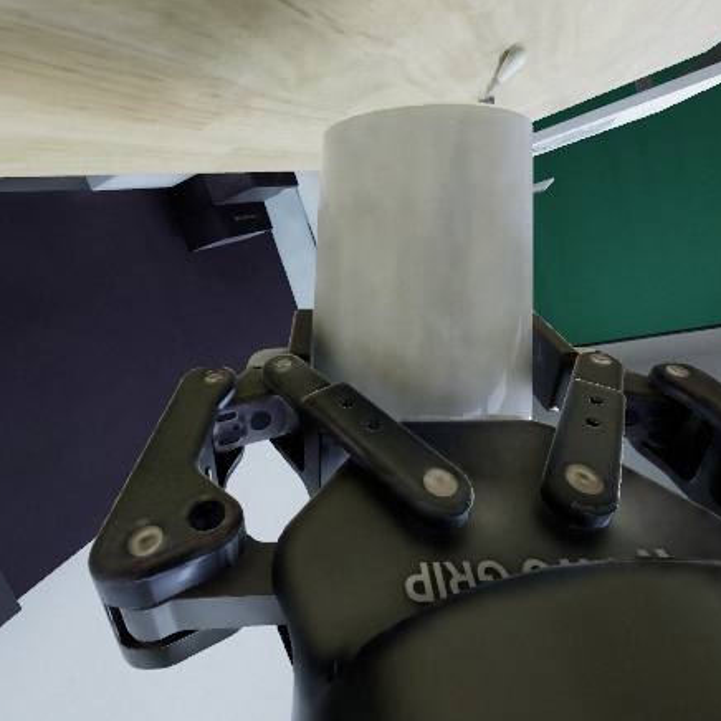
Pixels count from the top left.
In camera coordinates, the black box at pixel (202, 233) has a depth of 88.1 centimetres.
The estimated distance from the spot at (358, 394) to the black box at pixel (202, 233) is 90.8 centimetres.
Straight-line distance, the spot at (164, 159) to the spot at (410, 197): 22.9 centimetres.
